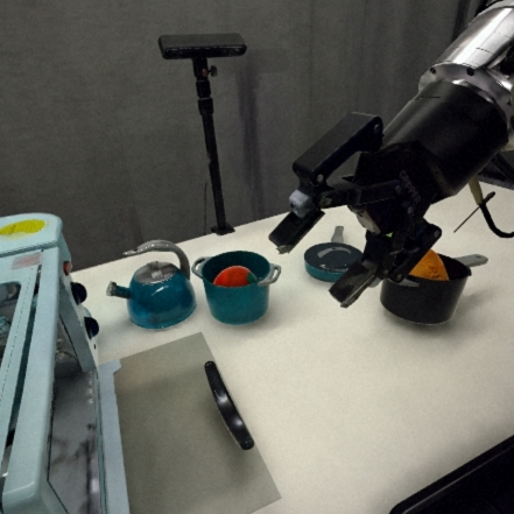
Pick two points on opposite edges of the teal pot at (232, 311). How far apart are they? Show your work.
Actual span: about 12.0 cm
Edges: (205, 293), (277, 280)
Span in the image = sqrt((277 - 205)^2 + (293 - 280)^2) = 73 px
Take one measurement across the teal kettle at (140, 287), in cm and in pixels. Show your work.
Actual span: about 14.0 cm
Edges: (107, 295), (189, 277)
Span in the image = sqrt((189 - 107)^2 + (295 - 277)^2) = 84 px
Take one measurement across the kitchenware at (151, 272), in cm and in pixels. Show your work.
Actual span: about 6.9 cm
Edges: (136, 272), (175, 272)
Span in the image = 175 - 136 = 39 px
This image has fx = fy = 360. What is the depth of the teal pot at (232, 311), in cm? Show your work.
Depth = focal length * actual span / span in the image = 360 * 12.0 / 73 = 59.2 cm
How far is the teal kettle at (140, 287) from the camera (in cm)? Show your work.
Depth = focal length * actual span / span in the image = 360 * 14.0 / 84 = 60.0 cm
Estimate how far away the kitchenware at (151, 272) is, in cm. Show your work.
Depth = focal length * actual span / span in the image = 360 * 6.9 / 39 = 63.7 cm
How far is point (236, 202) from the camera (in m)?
1.44
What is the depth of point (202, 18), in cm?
111.3
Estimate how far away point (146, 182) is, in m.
1.20
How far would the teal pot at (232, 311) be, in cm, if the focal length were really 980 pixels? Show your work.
Depth = focal length * actual span / span in the image = 980 * 12.0 / 73 = 161.1 cm
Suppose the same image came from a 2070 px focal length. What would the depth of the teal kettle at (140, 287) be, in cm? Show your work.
Depth = focal length * actual span / span in the image = 2070 * 14.0 / 84 = 345.0 cm
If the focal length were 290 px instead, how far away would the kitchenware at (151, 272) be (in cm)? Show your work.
Depth = focal length * actual span / span in the image = 290 * 6.9 / 39 = 51.3 cm
